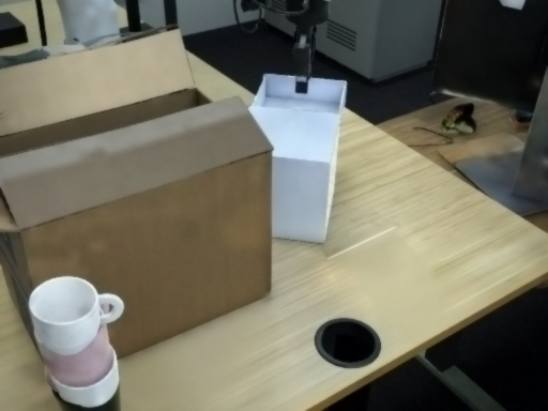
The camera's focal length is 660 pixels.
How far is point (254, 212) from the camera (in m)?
0.888
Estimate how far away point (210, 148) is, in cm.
82.1
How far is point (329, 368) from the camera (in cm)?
89.2
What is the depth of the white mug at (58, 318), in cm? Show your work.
True span ~ 6.8 cm
Edges: (38, 337), (94, 287)
Span in the image = sqrt((94 - 38)**2 + (337 - 287)**2) = 75 px
Depth = focal length * true span / span in the image = 660 * 6.8 / 75 = 59.8 cm
